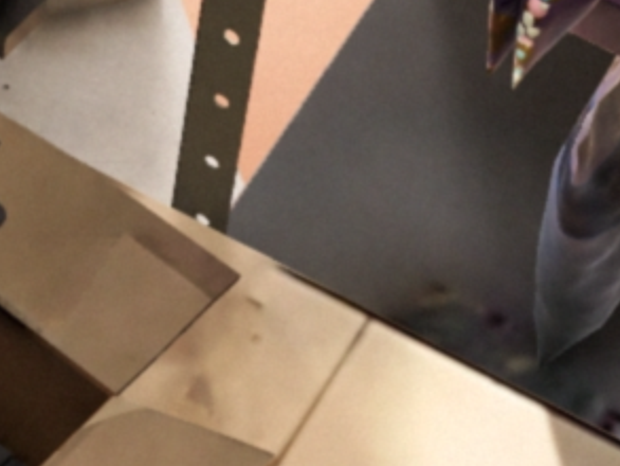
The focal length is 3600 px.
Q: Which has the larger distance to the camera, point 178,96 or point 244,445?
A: point 178,96
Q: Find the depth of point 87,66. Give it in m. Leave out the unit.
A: 2.59
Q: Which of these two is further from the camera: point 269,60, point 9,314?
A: point 269,60
